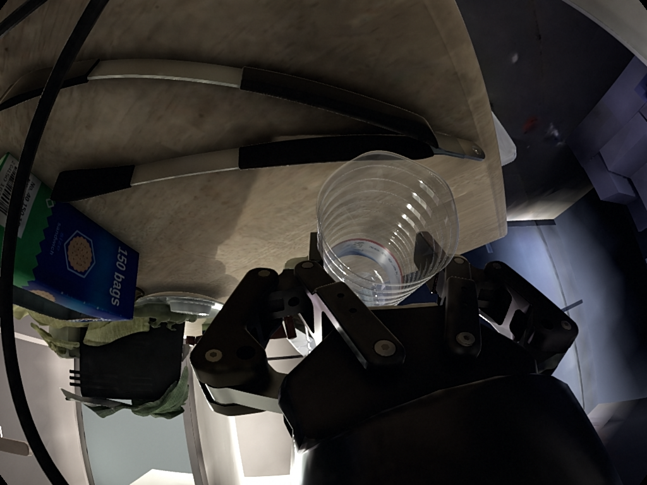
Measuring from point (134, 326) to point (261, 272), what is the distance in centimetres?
48.1

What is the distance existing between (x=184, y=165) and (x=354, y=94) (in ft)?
0.364

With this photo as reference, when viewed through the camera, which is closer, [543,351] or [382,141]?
[543,351]

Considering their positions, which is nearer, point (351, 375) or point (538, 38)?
point (351, 375)

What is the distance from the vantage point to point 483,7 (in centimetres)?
68.1

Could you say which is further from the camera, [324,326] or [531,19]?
[531,19]

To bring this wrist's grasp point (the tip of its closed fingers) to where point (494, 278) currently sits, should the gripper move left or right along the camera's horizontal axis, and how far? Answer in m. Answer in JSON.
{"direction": "right", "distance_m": 0.051}

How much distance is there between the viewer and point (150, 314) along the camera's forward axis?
1.263 ft

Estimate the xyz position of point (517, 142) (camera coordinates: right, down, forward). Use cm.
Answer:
(134.1, -69.1, 147.6)

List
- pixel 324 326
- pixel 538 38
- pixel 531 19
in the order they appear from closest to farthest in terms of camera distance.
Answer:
pixel 324 326 → pixel 531 19 → pixel 538 38

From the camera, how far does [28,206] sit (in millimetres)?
117

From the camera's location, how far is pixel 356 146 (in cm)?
16.0

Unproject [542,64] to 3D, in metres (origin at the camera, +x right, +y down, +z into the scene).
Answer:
(1.141, -0.930, 0.886)

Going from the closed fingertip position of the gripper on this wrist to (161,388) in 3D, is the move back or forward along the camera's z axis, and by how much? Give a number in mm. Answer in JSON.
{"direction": "forward", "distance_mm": 247}

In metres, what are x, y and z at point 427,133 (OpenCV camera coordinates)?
(0.063, -0.066, 0.149)

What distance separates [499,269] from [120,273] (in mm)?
315

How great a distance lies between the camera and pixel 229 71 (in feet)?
0.351

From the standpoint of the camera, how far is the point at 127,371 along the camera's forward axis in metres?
0.386

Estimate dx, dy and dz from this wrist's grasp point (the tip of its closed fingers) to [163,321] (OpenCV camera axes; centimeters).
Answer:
(-30.5, 13.6, 23.6)

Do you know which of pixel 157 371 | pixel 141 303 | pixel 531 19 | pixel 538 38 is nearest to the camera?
pixel 141 303

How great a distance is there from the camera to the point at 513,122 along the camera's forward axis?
130.1 centimetres

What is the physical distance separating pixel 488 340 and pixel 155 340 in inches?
22.21

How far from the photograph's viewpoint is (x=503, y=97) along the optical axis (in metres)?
1.130

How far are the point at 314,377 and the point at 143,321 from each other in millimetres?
519

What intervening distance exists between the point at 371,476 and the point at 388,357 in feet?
0.127

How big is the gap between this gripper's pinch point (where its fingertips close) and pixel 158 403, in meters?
0.501

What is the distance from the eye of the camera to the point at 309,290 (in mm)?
104
